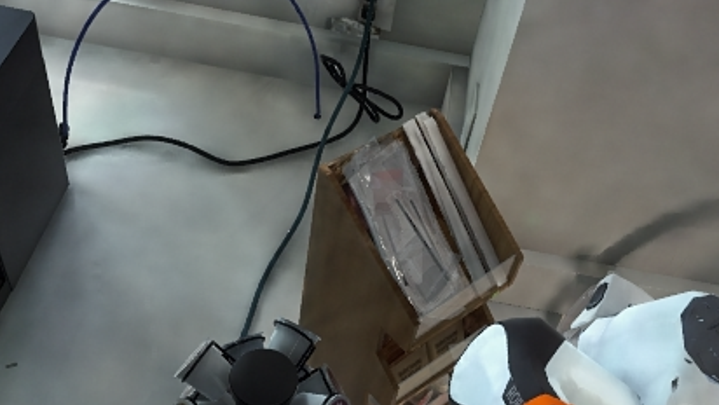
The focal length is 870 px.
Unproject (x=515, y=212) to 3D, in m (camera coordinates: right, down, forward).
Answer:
(0.219, 0.014, 1.227)

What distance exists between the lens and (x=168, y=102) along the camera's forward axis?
1.549 m

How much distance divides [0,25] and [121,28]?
47.3 cm

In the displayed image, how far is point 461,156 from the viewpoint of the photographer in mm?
985

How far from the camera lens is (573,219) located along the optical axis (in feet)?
4.009

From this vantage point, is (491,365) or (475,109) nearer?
(491,365)

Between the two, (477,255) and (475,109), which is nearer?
(477,255)

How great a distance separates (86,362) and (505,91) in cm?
66.3

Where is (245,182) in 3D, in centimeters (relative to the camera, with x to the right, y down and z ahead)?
(-18.8, -3.3, 144.2)

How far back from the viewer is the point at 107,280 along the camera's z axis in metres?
1.279

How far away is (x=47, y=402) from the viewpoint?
1137 millimetres

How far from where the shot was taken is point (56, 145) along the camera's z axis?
1.308 metres

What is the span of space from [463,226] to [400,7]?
64.3 cm

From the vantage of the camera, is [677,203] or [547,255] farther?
[547,255]

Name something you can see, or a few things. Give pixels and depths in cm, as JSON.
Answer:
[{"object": "black coffee pod carousel", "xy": [271, 369], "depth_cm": 82.1}, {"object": "wooden stand organizer", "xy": [344, 325], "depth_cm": 102.9}, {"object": "paper wrapped utensils", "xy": [454, 226], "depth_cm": 98.3}]

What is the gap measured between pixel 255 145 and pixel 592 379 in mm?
1000

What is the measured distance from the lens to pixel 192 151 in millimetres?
1450

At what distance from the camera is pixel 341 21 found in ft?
4.976
